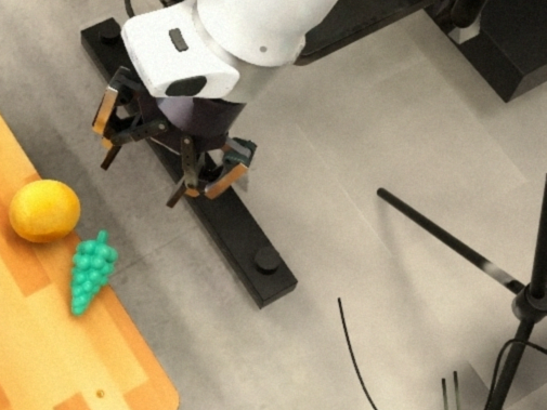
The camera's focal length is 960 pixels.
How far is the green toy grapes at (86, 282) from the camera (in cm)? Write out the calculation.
Physical span ≈ 8.6 cm
Endpoints: (77, 315), (103, 230)
Apparent span = √((103 - 77)² + (315 - 230)²) = 89 px
Depth = focal length · physical span / apparent span = 960 · 8.6 / 89 = 92.8 cm
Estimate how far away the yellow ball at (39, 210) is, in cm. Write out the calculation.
Physical span ≈ 6.8 cm
Endpoints: (9, 210), (80, 210)
Apparent span = 80 - 9 = 71 px
Depth = focal length · physical span / apparent span = 960 · 6.8 / 71 = 91.9 cm
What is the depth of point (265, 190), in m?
1.67
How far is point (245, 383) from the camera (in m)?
1.50
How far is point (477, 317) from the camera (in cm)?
158.0
